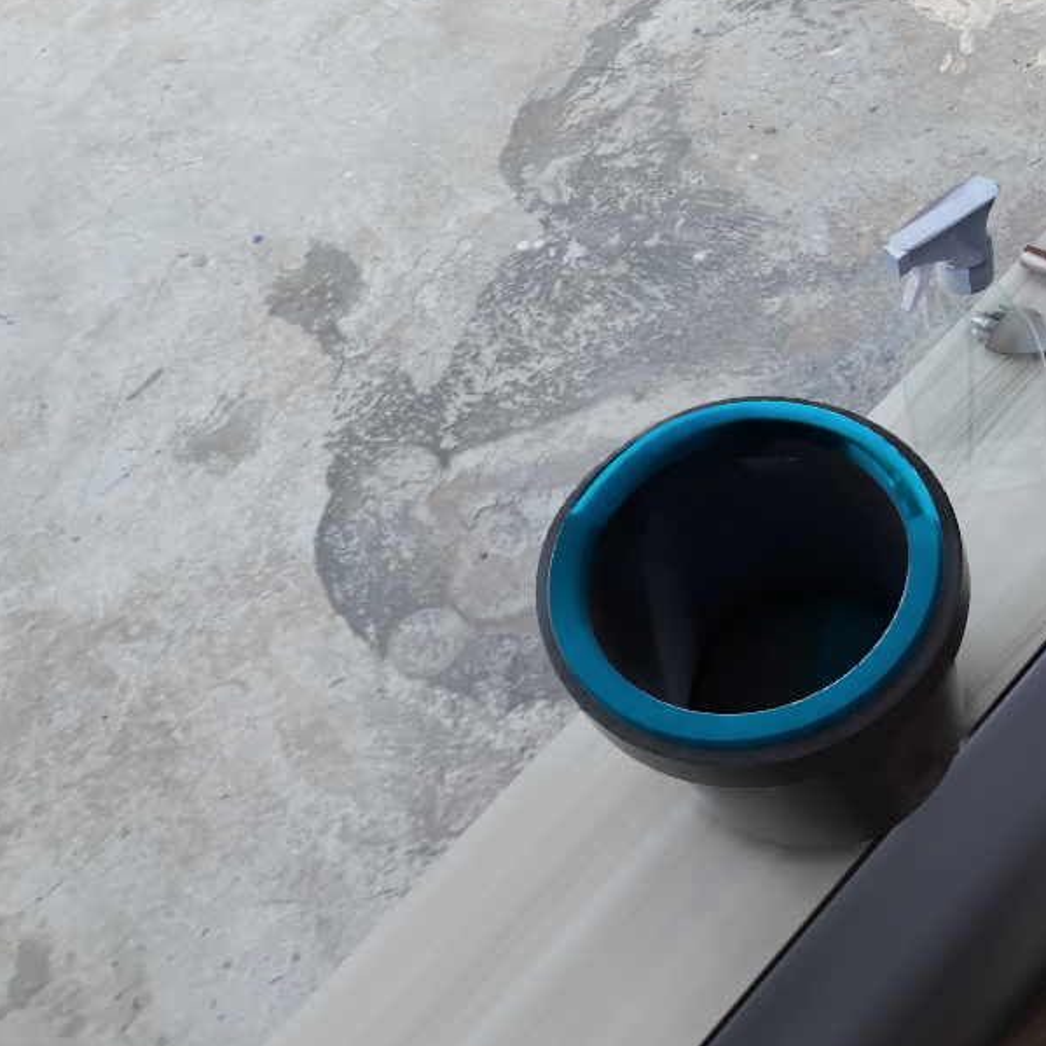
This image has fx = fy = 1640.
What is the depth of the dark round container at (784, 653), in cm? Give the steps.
Actual size ≈ 27.4 cm
Opposite edges: (588, 473), (961, 736)
Size in the image = √((961 - 588)² + (736 - 473)²) = 456 px
Depth = focal length · actual size / size in the image = 1640 · 27.4 / 456 = 98.5 cm
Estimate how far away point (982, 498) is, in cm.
112.2
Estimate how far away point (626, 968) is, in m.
0.963
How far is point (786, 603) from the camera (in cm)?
107.3
